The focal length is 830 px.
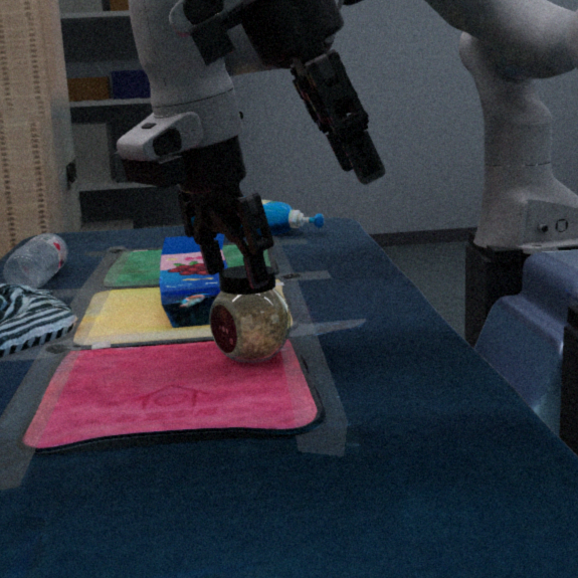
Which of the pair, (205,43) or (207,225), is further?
(207,225)

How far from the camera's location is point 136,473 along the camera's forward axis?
2.338ft

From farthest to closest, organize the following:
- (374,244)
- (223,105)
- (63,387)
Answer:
(374,244)
(63,387)
(223,105)

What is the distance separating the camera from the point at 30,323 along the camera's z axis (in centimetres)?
107.8

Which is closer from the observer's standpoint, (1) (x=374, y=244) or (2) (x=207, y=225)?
(2) (x=207, y=225)

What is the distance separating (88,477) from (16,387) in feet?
0.85

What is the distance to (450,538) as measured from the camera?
1.947 feet

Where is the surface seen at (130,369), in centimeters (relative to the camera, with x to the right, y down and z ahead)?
(-18.2, 9.2, 95.7)

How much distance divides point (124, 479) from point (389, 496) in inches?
8.80

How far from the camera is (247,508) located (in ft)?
2.13

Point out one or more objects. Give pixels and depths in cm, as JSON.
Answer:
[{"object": "clear plastic water bottle", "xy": [49, 256], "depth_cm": 135.5}, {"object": "glass jar", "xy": [260, 327], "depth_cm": 92.4}, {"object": "pink mat", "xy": [180, 407], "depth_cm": 83.7}]

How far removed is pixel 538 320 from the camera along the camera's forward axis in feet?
4.01

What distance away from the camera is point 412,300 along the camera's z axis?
1.19 m

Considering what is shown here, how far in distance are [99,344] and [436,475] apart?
1.690 feet

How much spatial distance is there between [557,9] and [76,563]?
107.7cm

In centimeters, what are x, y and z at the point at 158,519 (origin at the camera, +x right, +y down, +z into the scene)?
(-10.0, 17.7, 63.8)

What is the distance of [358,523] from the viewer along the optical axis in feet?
2.03

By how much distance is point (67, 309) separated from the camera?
3.950 ft
